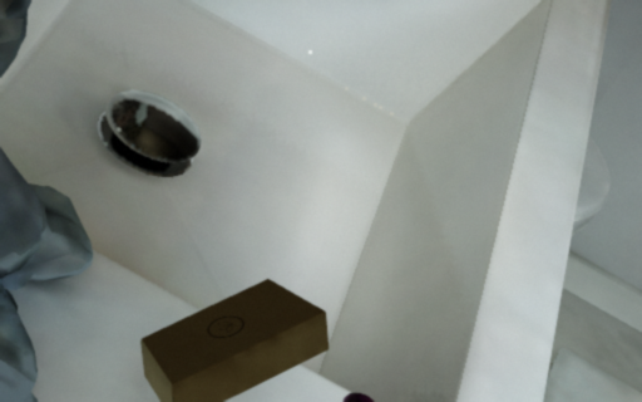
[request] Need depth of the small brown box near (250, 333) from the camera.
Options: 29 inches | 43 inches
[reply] 29 inches
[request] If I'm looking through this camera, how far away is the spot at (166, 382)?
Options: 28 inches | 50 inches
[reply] 28 inches
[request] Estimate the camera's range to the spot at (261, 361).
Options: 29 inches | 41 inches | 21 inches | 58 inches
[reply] 29 inches
